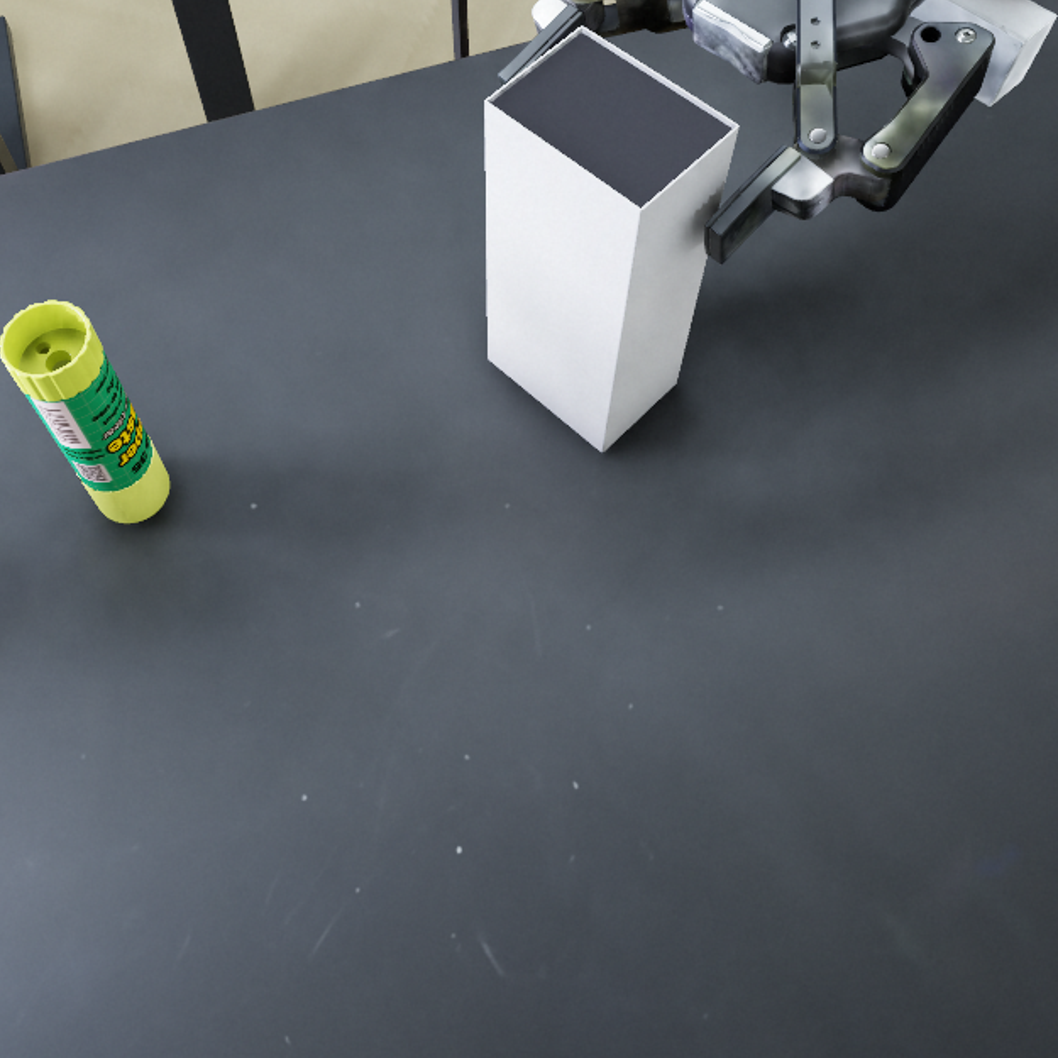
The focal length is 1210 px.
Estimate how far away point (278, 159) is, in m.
0.578
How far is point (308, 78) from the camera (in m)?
1.626
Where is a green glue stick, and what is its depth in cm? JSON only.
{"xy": [80, 385], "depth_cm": 39.7}
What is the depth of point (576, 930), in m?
0.394
